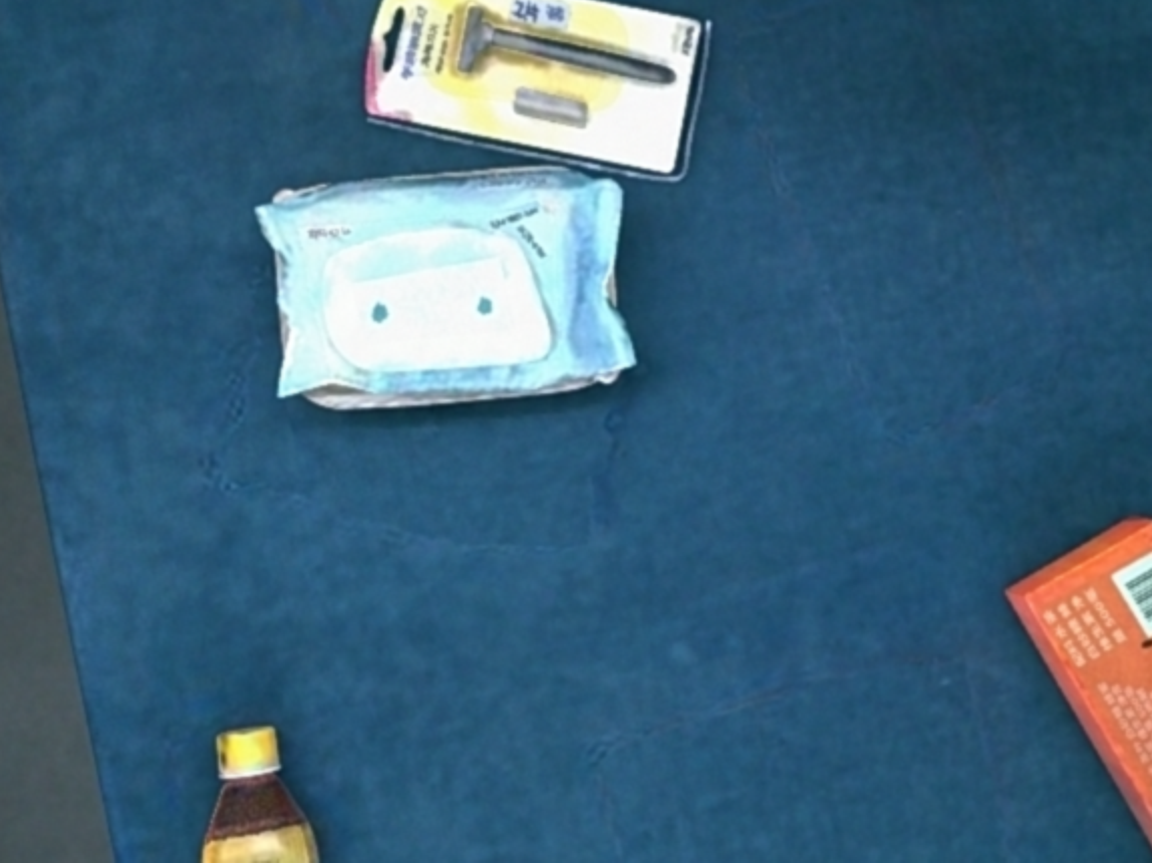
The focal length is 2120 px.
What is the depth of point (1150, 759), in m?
1.181
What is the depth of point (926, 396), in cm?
125.0
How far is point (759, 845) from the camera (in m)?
1.223
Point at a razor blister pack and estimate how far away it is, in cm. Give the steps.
Location: (484, 65)
Edge pixels: (371, 36), (686, 97)
Apparent span = √((686 − 371)² + (97 − 36)²) = 321 px
True span ≈ 18.9 cm
Depth = focal length × true span ÷ apparent span = 2120 × 18.9 ÷ 321 = 124.8 cm
